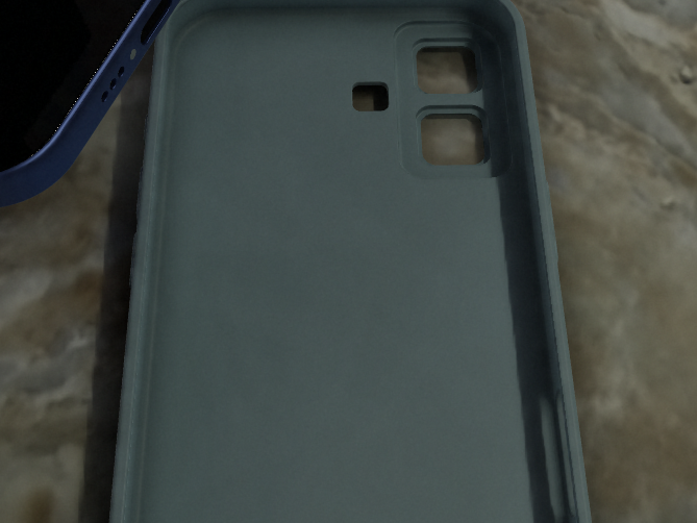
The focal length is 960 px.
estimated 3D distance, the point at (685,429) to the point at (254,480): 7 cm
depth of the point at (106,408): 17 cm
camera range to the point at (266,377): 17 cm
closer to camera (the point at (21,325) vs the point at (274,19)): the point at (21,325)
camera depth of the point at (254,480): 16 cm
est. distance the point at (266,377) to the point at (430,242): 4 cm
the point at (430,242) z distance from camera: 18 cm
